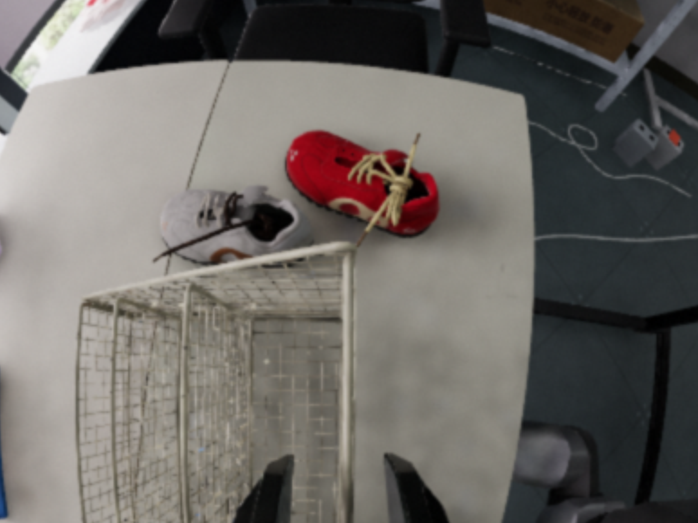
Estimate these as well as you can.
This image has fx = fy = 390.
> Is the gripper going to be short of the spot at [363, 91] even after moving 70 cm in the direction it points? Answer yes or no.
no
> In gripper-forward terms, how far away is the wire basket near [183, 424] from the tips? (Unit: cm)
2.9 cm
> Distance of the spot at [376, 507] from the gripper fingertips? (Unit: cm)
24.6 cm
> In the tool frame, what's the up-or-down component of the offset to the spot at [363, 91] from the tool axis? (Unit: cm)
23.6 cm up
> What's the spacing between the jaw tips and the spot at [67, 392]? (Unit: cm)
39.4 cm
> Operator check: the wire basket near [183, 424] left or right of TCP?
left
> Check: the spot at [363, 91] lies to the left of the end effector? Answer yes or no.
no
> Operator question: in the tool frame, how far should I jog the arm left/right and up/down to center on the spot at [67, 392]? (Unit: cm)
31.7 cm left; 10.5 cm down
